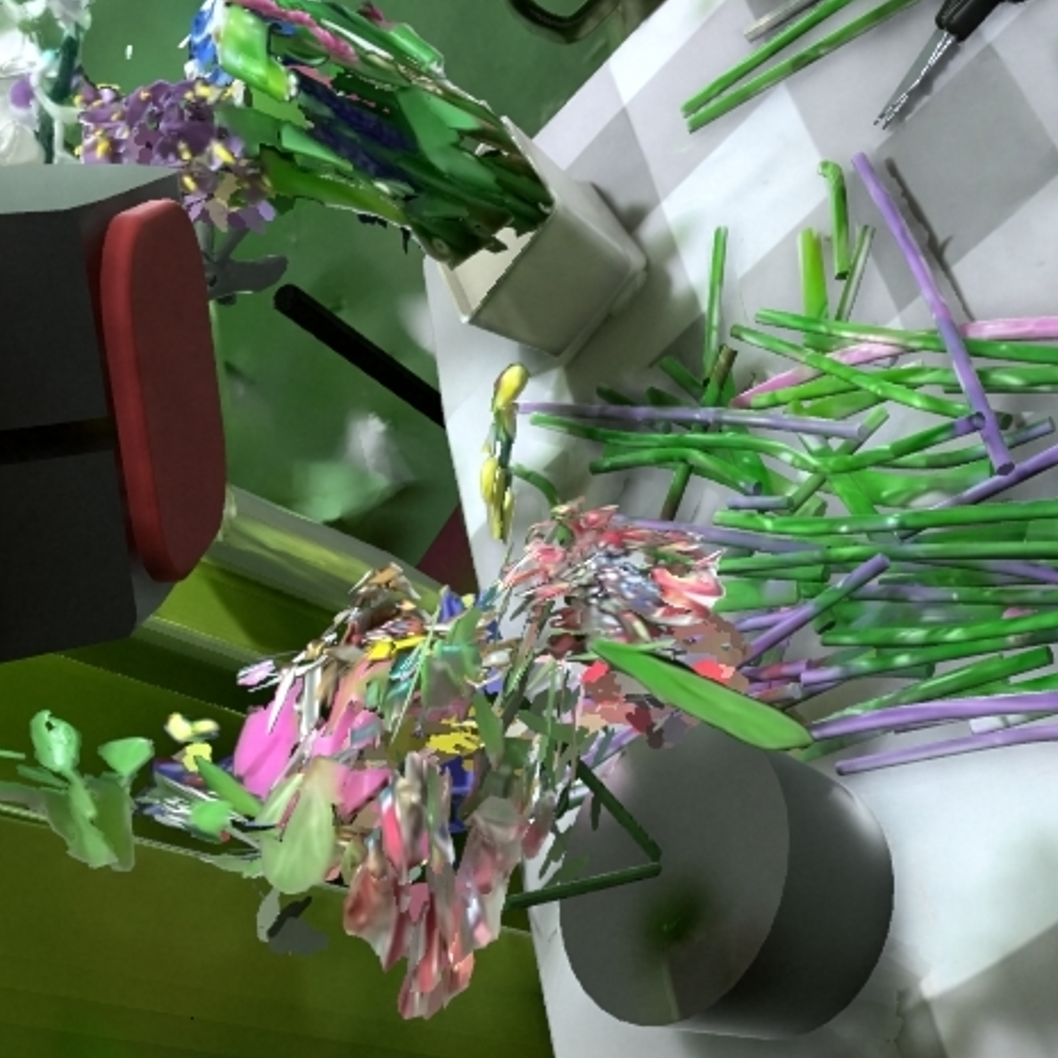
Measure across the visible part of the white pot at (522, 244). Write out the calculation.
True size ≈ 21.0 cm
Opposite edges: (183, 41), (623, 279)
Size in the image = sqrt((623 - 183)^2 + (279 - 41)^2) = 500 px
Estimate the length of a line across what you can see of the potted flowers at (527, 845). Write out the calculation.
True size ≈ 16.3 cm
Opposite edges: (371, 568), (628, 1023)
Size in the image = sqrt((628 - 371)^2 + (1023 - 568)^2) = 523 px
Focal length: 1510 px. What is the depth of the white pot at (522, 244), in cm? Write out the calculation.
Distance = focal length * true size / size in the image = 1510 * 21.0 / 500 = 63.4 cm
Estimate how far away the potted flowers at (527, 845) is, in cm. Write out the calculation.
Distance = focal length * true size / size in the image = 1510 * 16.3 / 523 = 47.1 cm
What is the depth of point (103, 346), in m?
0.129
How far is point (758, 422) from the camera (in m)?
0.576
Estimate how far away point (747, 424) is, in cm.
58.3
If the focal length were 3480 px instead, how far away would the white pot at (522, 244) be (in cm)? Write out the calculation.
Distance = focal length * true size / size in the image = 3480 * 21.0 / 500 = 146.2 cm
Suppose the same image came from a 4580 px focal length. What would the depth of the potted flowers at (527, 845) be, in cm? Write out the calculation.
Distance = focal length * true size / size in the image = 4580 * 16.3 / 523 = 142.7 cm
